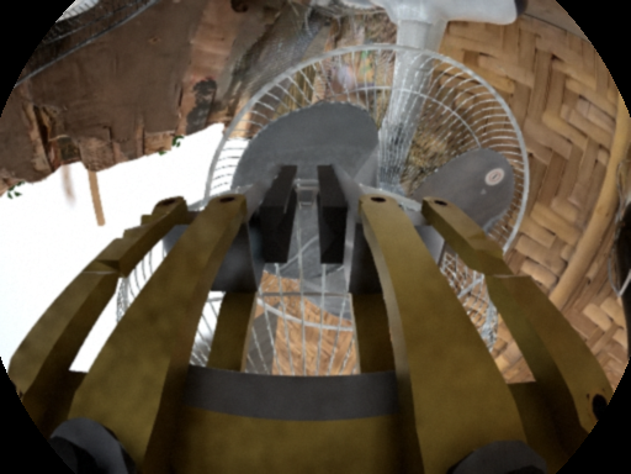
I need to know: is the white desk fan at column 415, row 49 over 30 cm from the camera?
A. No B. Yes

A

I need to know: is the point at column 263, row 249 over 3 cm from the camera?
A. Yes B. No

A

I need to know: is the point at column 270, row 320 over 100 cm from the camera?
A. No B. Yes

B

